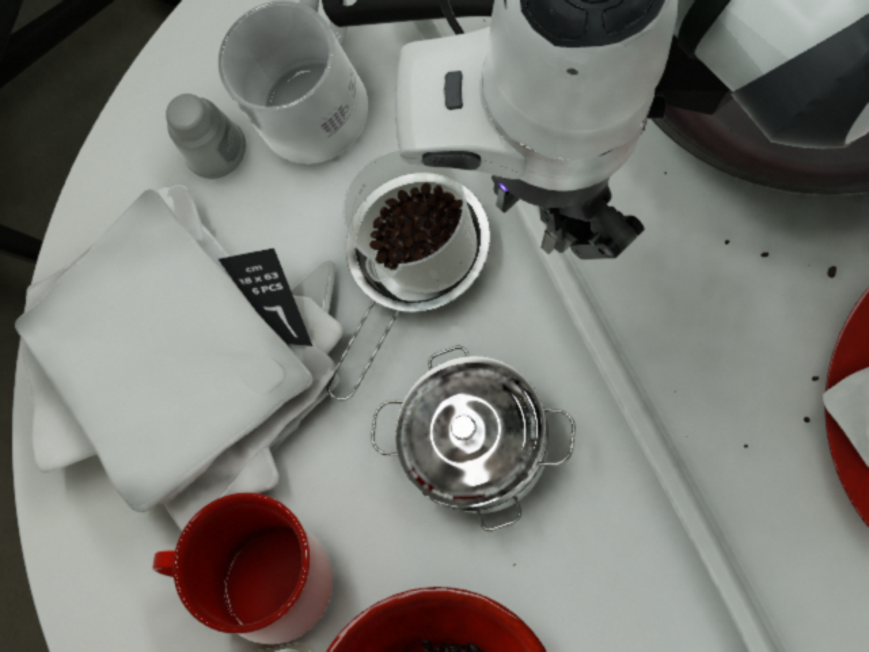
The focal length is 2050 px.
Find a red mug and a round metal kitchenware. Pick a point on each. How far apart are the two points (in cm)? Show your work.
Red mug: at (243, 564), depth ≈ 138.6 cm
Round metal kitchenware: at (444, 425), depth ≈ 133.1 cm
Gap in the image plane ≈ 16.6 cm
Depth gap = 138.6 - 133.1 = 5.5 cm
Total distance = sqrt(gap in the image plane^2 + depth gap^2) = sqrt(16.6^2 + 5.5^2) = 17.5 cm
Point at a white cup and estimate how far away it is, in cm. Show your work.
Location: (315, 106)
Edges: (249, 11), (351, 143)
Apparent size = sqrt((351 - 249)^2 + (143 - 11)^2) = 167 px
Real size ≈ 12.1 cm
Distance from the camera = focal length * real size / apparent size = 2050 * 12.1 / 167 = 148.5 cm
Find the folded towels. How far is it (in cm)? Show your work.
Location: (166, 386)
Edges: (74, 264), (226, 448)
Apparent size = sqrt((226 - 74)^2 + (448 - 264)^2) = 239 px
Real size ≈ 16.5 cm
Distance from the camera = focal length * real size / apparent size = 2050 * 16.5 / 239 = 141.5 cm
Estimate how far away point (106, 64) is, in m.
2.36
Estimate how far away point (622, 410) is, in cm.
133.4
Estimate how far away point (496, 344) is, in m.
1.40
